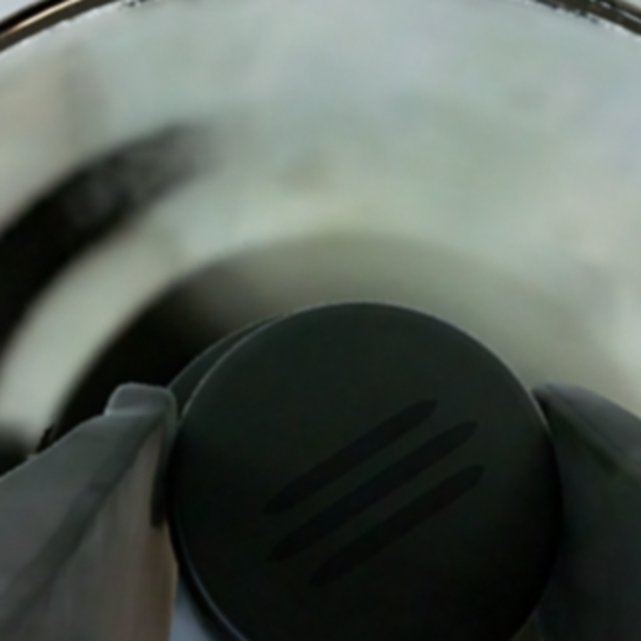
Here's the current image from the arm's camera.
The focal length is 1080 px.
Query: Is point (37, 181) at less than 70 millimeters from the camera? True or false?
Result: False
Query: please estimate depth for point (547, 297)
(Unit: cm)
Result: Around 13.8 centimeters
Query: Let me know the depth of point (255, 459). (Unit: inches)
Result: Around 3.9 inches
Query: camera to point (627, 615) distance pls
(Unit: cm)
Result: Around 8.7 centimeters
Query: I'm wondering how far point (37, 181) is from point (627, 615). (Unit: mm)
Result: Around 97 millimeters
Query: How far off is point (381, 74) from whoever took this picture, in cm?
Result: Around 15.4 centimeters
